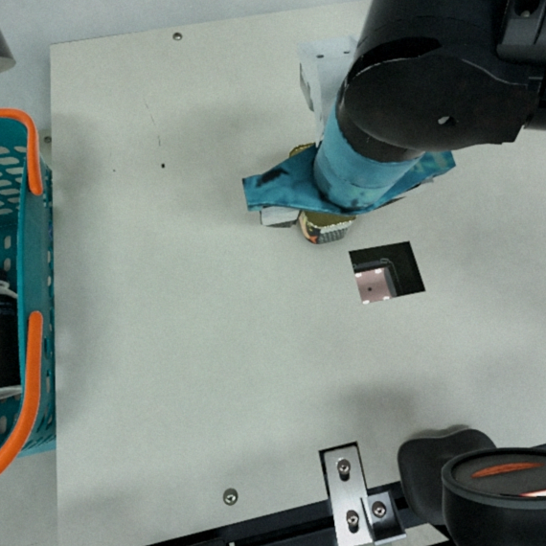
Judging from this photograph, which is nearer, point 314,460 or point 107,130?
point 314,460

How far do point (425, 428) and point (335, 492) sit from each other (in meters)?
0.10

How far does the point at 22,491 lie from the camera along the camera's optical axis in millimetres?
470

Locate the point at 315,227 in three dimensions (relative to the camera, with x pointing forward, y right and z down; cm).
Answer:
(36.5, 4.2, -4.5)

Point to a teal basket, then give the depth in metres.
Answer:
(29, 420), 0.304 metres

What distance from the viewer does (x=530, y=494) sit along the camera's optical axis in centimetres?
21.0

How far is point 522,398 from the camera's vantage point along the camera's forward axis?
0.36 m

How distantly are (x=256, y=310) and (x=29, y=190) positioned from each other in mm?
253

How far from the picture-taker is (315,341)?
0.38m

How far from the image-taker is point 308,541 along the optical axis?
32.8 centimetres

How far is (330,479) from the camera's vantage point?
0.34 m

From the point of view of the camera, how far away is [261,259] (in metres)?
0.41

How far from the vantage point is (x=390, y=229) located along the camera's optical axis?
0.42 meters

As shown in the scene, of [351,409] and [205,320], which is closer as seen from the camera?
[351,409]

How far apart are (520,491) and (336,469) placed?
0.528 feet

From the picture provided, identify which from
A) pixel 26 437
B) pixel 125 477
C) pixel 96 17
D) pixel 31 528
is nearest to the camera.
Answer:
pixel 26 437

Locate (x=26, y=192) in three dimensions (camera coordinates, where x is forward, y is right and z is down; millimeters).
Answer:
(365, -236, -78)

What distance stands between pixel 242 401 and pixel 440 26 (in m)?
0.33
